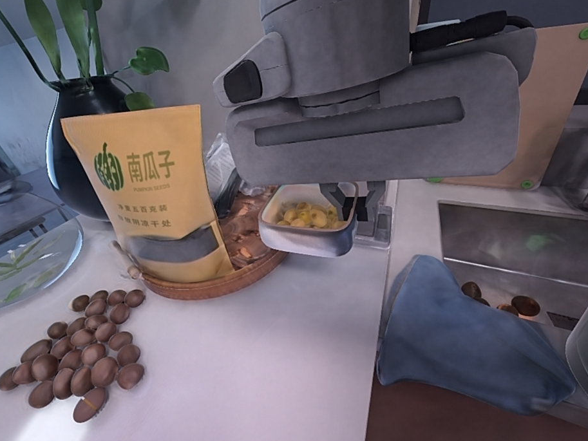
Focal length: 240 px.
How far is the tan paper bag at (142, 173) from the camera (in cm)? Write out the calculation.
True size: about 20.7 cm
Edge pixels: (129, 111), (165, 280)
Apparent size = sqrt((165 - 129)^2 + (280 - 111)^2) = 173 px
Depth = focal length * true size / apparent size = 240 * 20.7 / 173 = 28.7 cm
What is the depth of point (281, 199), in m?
0.282
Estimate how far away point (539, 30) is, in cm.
54.4
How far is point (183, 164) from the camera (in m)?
0.263
